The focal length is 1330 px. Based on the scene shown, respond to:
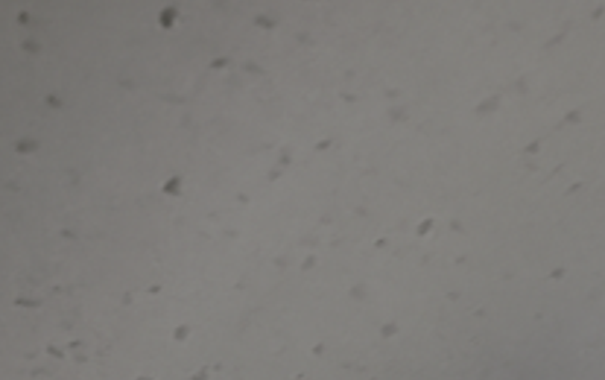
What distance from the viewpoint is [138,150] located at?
0.200m

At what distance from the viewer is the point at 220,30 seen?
0.196m

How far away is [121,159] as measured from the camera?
0.654ft

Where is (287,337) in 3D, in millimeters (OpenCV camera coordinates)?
(-3, 26, 238)

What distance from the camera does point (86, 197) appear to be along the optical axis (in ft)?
0.657

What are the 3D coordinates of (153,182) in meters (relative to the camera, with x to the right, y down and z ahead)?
(-0.023, -0.001, 0.205)

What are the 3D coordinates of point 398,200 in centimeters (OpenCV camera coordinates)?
(1.7, 0.2, 23.3)

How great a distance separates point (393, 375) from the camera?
0.258m

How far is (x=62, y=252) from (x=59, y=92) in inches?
1.10

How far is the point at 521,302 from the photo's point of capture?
10.46 inches

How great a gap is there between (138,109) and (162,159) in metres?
0.010

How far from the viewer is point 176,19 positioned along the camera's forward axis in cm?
19.1

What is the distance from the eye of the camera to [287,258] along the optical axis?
227 millimetres

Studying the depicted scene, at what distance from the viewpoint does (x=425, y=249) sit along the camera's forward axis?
0.797ft
